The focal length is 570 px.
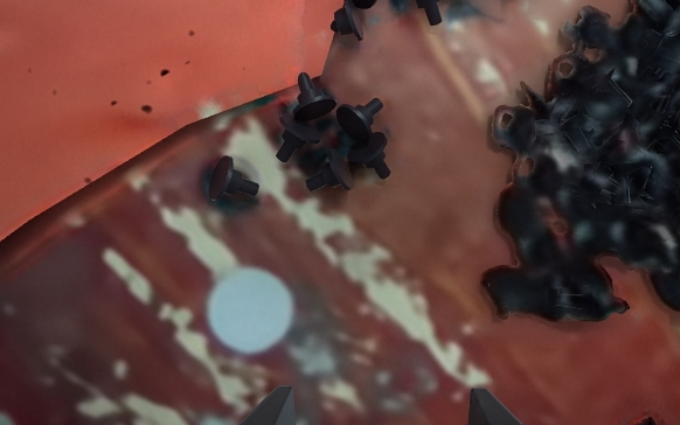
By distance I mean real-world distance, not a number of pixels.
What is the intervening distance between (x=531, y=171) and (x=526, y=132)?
0.014 meters

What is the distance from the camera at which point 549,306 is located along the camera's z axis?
0.198 meters

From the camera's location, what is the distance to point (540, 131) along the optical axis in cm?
18.3

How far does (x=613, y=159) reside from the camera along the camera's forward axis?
0.643 ft

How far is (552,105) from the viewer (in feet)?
0.609

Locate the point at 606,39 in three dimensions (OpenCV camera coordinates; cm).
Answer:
(9.2, -6.0, 19.0)

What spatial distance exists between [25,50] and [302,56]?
2.88 inches

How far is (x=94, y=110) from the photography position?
15.9 centimetres

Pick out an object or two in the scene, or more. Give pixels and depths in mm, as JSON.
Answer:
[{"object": "pin", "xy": [313, 106], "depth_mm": 172}]

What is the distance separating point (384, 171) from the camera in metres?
0.182

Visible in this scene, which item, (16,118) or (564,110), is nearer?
(16,118)

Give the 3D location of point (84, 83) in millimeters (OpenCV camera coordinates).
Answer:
(-68, -34, 156)

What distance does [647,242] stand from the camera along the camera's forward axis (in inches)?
7.95

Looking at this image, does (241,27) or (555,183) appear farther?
(555,183)

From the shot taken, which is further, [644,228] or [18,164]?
[644,228]

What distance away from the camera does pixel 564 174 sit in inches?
7.65

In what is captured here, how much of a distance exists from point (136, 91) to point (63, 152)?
0.025 m
